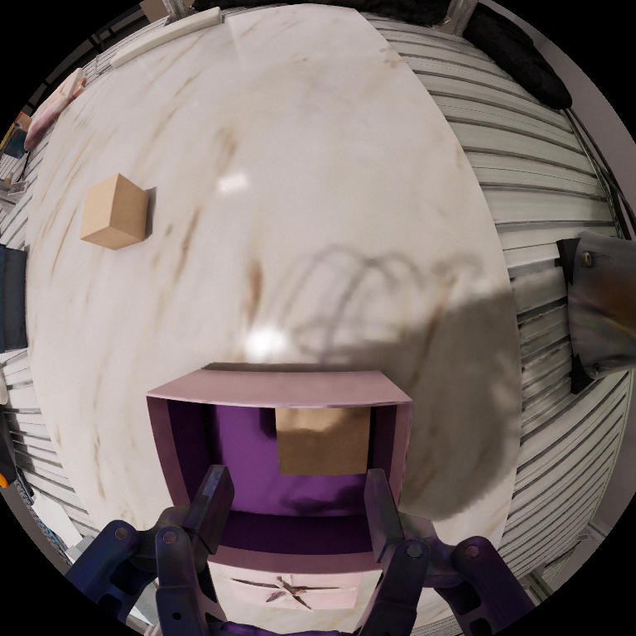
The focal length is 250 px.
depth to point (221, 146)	0.178 metres.
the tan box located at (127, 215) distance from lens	0.150 metres.
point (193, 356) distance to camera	0.179 metres.
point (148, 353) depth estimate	0.179 metres.
